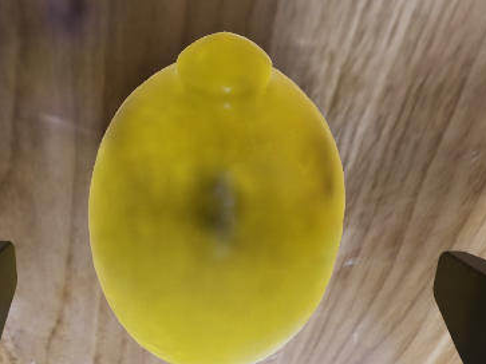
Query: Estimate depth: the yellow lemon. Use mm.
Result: That's 95 millimeters.
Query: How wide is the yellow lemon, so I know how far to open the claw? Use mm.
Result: The yellow lemon: about 59 millimeters.
